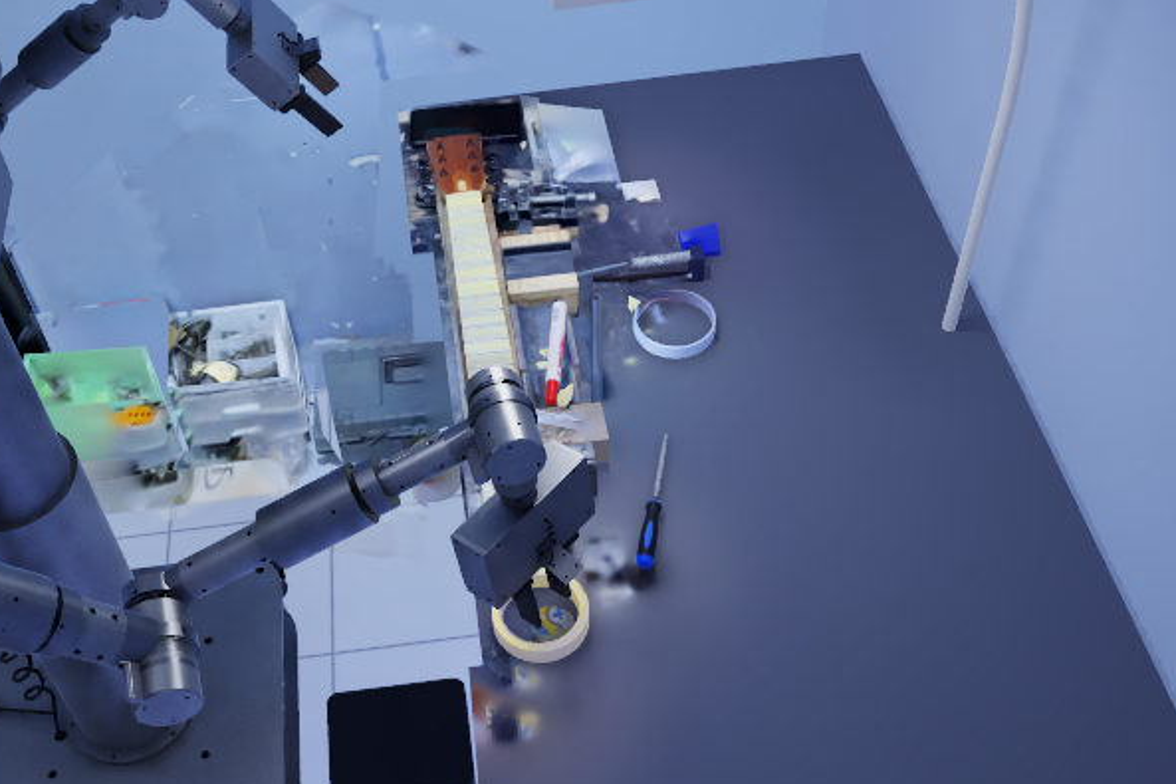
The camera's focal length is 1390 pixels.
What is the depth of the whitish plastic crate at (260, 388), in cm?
246.6
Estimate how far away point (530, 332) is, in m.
1.691
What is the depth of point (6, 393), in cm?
147.3
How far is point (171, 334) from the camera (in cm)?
257.6
